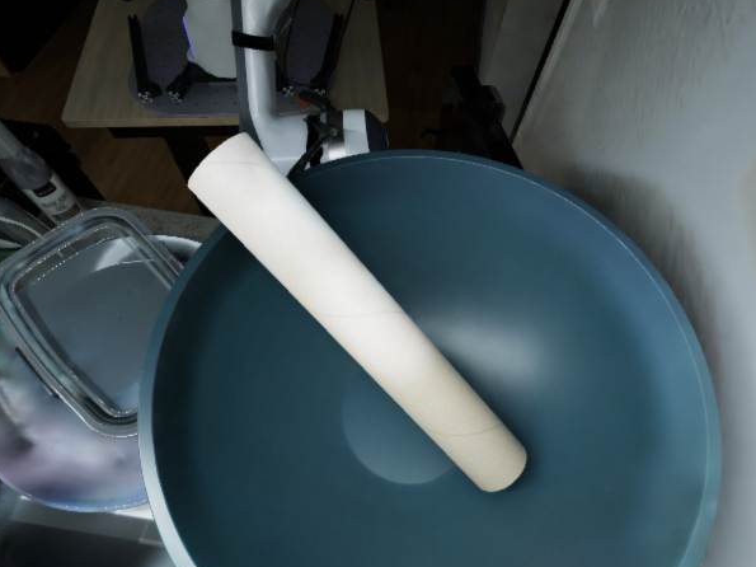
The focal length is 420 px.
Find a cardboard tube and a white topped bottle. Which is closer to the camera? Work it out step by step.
Cardboard tube: at (267, 196), depth ~ 21.2 cm
White topped bottle: at (27, 179), depth ~ 59.2 cm
Compare the depths: 21.2 < 59.2
Answer: cardboard tube
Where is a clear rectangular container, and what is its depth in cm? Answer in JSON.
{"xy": [88, 282], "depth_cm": 35.0}
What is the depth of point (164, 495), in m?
0.184
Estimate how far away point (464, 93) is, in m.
0.497
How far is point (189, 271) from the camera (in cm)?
23.1
